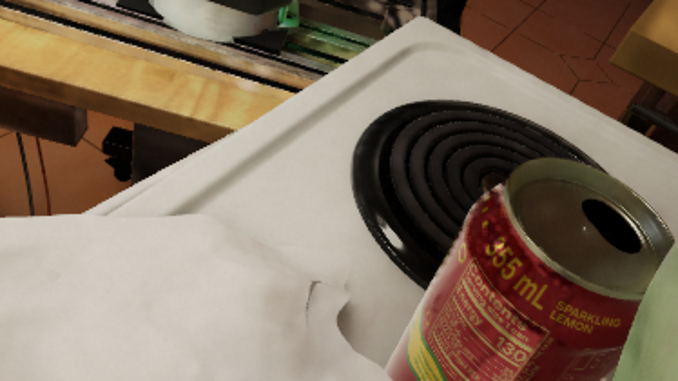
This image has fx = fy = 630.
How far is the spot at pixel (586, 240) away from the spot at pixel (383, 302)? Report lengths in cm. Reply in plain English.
Roughly 13.3 cm in a straight line.
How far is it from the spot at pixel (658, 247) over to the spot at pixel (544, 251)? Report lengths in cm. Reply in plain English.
Approximately 4.2 cm.
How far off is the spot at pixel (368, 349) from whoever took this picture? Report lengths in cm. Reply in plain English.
Approximately 27.8 cm.
